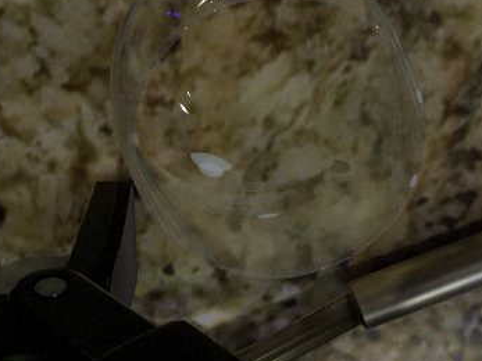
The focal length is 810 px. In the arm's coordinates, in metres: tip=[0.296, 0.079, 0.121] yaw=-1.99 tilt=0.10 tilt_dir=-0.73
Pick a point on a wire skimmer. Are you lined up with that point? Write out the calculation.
Wire skimmer: pixel (439, 267)
Spot straight below the gripper: (279, 92)
Offset right in the image ≈ 0.057 m
Offset up in the image ≈ -0.058 m
Image right, in the arm's axes = (cos(yaw), sin(yaw)) = (cos(-1.99), sin(-1.99)) = (-0.407, -0.913)
Image up, in the arm's axes = (-sin(yaw), cos(yaw)) = (0.913, -0.407)
Move = offset right · image right + offset up · image up = 0.057 · (-0.407, -0.913) + (-0.058) · (0.913, -0.407) = (-0.076, -0.028) m
New position = tip + move = (0.296, 0.079) + (-0.076, -0.028) = (0.220, 0.051) m
Length of the move = √((-0.076)² + (-0.028)²) = 0.081 m
Lined up (within 0.02 m)? 0.081 ≥ 0.02, so no
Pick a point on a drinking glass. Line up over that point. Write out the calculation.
Drinking glass: pixel (222, 100)
Spot straight below the gripper: (279, 92)
Offset right in the image ≈ -0.019 m
Offset up in the image ≈ -0.003 m
Image right, in the arm's axes = (cos(yaw), sin(yaw)) = (cos(-1.99), sin(-1.99)) = (-0.407, -0.913)
Image up, in the arm's axes = (-sin(yaw), cos(yaw)) = (0.913, -0.407)
Move = offset right · image right + offset up · image up = -0.019 · (-0.407, -0.913) + (-0.003) · (0.913, -0.407) = (0.005, 0.019) m
New position = tip + move = (0.296, 0.079) + (0.005, 0.019) = (0.301, 0.098) m
Length of the move = √(0.005² + 0.019²) = 0.01965 m
Lined up to begin with (within 0.02 m)? 0.01965 < 0.02, so yes
